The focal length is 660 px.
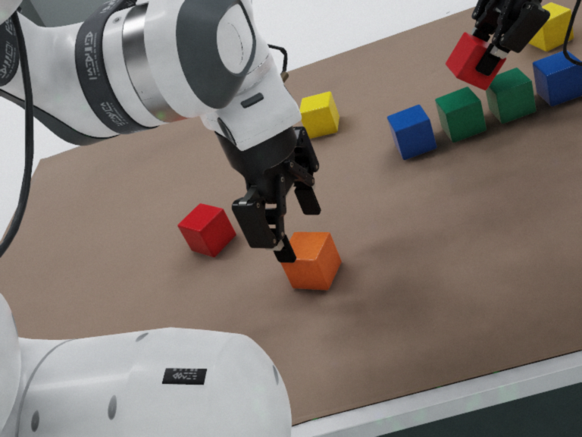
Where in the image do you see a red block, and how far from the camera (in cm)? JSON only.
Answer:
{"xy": [466, 60], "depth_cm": 84.3}

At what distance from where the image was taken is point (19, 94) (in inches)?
19.40

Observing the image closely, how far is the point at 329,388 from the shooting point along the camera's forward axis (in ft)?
2.15

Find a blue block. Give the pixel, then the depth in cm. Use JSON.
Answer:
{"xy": [409, 145], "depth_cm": 89.9}

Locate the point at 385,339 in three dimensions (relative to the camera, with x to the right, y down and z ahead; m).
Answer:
(0.097, 0.124, 0.680)

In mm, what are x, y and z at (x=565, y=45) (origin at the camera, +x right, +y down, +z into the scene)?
(319, -201, 771)

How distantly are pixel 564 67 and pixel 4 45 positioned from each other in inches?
27.27

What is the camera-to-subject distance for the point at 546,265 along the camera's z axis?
2.235 feet

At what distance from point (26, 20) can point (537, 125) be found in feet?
2.11

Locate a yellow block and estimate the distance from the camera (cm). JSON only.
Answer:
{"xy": [323, 120], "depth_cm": 102.2}

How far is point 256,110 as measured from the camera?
0.59 meters

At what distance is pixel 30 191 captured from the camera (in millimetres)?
1258

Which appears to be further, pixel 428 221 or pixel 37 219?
pixel 37 219

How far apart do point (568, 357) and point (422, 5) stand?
2.934 feet

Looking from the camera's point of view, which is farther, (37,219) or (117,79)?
(37,219)

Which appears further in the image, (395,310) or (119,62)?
(395,310)

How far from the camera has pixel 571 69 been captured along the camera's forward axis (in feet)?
2.83

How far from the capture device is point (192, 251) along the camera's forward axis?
92.0cm

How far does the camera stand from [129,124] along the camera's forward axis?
534 millimetres

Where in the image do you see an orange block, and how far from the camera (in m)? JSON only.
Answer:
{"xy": [317, 271], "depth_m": 0.747}

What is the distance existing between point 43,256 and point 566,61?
819mm

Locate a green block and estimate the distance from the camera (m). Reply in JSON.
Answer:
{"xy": [518, 103], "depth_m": 0.883}
